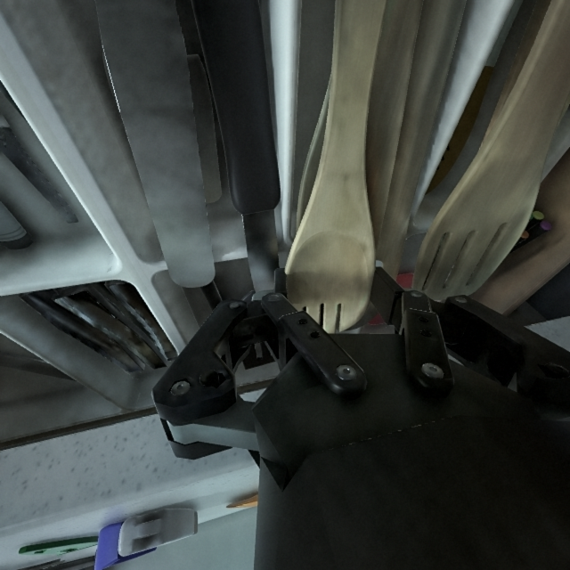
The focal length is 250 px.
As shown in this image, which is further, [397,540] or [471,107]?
[471,107]

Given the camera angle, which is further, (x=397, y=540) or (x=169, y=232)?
(x=169, y=232)

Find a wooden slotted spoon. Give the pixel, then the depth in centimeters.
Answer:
[325, 241], 14.6 centimeters

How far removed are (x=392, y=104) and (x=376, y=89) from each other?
0.037 ft

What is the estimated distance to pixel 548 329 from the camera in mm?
185

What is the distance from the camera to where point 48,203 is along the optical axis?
152 millimetres

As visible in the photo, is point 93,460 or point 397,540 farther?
point 93,460

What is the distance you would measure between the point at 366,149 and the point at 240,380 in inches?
11.42

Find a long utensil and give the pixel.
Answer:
(159, 109)

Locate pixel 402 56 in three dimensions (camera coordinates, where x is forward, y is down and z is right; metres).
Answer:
(0.111, -0.102, 0.052)

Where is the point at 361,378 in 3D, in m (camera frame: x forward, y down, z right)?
(0.071, 0.027, 0.022)

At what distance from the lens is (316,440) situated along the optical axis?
0.196ft

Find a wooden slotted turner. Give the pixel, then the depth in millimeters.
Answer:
[494,198], 142 millimeters

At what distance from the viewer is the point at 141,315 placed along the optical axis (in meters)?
0.21

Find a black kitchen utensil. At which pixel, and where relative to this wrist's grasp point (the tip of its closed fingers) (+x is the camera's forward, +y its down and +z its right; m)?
[234, 46], offset (-0.066, -0.096, -0.050)

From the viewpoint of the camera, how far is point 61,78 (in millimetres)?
94

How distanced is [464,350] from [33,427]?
1.407 feet

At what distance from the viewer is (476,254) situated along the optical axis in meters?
0.17

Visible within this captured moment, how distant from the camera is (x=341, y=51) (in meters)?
0.09

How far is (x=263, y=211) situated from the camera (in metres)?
0.15

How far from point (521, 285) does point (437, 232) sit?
137mm
